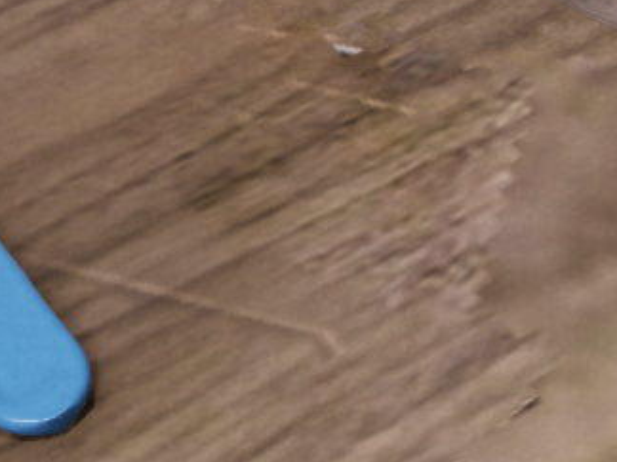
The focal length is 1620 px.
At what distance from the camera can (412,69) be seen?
0.238 metres

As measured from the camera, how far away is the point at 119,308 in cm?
21.4

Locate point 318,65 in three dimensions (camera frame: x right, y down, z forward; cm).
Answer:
(0.2, -2.4, 24.0)

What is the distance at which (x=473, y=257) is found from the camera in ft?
0.697

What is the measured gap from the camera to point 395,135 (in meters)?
0.229

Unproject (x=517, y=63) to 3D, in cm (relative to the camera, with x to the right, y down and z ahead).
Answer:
(3.1, -2.5, 23.6)

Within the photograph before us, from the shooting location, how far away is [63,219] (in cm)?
22.5

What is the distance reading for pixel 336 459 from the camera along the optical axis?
19.4 cm

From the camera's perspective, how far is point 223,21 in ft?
0.816

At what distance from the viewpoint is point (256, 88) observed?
23.8 cm

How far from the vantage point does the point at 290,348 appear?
0.676 ft

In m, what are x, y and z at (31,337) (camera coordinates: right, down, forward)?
(-0.034, 0.013, 0.207)

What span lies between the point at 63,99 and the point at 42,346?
4.9cm
